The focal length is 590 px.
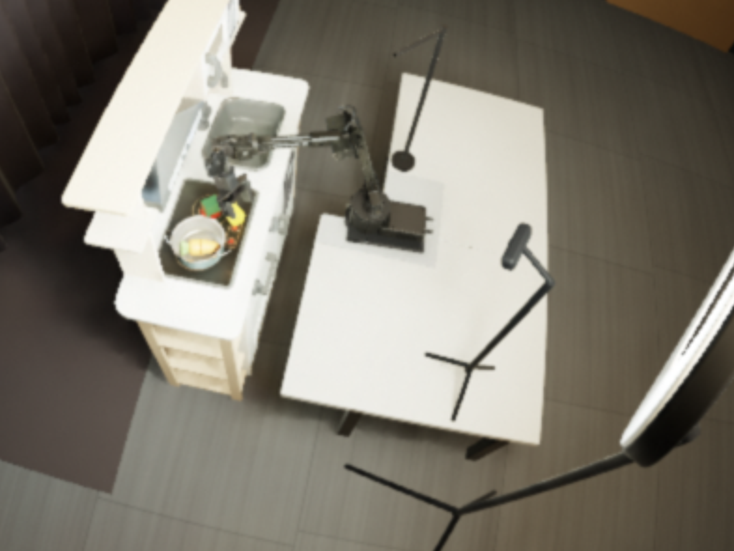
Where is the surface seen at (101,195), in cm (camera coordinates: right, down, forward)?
(-42.7, -13.7, 88.6)

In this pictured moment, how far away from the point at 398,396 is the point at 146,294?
0.624m

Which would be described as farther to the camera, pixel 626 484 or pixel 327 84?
pixel 327 84

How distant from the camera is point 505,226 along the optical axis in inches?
64.12

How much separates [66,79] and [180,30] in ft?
4.090

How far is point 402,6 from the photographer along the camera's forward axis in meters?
2.713

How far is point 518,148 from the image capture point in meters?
1.780

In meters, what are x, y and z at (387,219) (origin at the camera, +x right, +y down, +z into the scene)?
(0.053, -0.143, 1.507)

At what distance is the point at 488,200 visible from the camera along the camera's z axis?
1662 mm

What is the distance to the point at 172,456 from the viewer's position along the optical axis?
5.262 feet

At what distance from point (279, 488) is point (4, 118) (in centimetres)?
149.9

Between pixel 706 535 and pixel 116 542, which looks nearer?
pixel 116 542

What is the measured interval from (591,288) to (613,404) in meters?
0.443

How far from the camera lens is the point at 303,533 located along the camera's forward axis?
156.4 cm

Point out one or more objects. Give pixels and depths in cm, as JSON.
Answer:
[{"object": "metal pot", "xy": [195, 225], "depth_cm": 131.0}]

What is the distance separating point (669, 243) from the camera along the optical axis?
2.284 m

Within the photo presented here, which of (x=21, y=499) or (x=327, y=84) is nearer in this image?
(x=21, y=499)

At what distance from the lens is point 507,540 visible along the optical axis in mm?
1639
